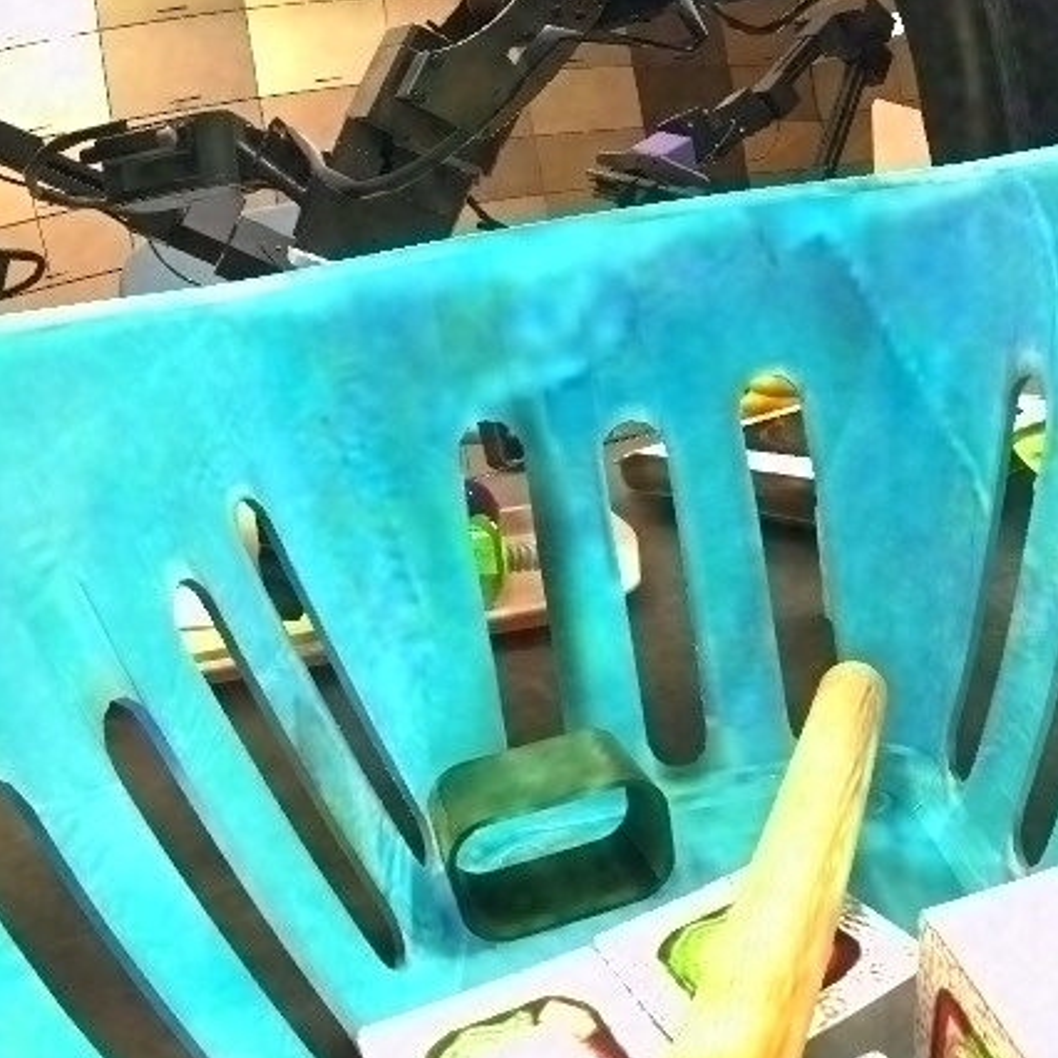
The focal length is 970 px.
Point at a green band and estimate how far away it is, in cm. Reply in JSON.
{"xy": [604, 877], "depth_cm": 18.5}
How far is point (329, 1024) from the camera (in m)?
0.159
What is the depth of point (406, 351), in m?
0.207
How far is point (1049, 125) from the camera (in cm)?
80.8
